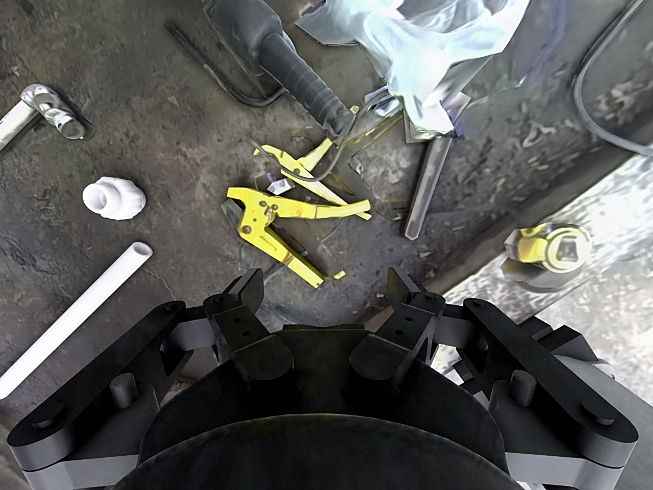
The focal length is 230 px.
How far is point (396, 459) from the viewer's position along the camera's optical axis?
0.077 feet

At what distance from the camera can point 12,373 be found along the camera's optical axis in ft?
1.48

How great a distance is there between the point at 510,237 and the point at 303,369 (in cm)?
35.7

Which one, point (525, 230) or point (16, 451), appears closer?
point (16, 451)

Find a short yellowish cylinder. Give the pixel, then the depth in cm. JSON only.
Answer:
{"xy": [568, 242], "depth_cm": 28.4}

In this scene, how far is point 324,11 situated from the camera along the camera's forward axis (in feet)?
1.06

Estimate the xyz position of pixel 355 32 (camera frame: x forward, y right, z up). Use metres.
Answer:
(0.310, 0.039, 0.285)

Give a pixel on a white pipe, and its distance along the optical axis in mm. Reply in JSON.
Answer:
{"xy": [129, 256], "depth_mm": 385}

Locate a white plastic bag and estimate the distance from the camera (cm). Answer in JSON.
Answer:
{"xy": [434, 27], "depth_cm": 27.5}

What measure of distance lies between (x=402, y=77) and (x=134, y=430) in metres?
0.36

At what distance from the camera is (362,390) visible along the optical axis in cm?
5.5

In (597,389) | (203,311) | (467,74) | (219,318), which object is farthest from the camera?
(597,389)

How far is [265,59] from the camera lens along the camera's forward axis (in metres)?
0.26

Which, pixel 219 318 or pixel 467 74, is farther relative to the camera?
pixel 467 74

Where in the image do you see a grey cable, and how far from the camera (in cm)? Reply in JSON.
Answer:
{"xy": [597, 130], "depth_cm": 30.9}

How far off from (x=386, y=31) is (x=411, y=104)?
0.08 meters

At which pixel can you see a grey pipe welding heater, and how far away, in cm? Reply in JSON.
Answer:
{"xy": [267, 70], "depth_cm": 26.7}

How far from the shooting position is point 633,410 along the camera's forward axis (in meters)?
0.23

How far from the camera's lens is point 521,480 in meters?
0.05

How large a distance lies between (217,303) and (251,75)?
327 millimetres

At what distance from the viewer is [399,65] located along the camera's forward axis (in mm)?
271

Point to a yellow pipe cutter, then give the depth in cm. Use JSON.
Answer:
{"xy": [256, 217], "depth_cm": 36.8}

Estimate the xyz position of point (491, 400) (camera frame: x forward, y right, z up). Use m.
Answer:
(0.068, 0.048, -0.046)
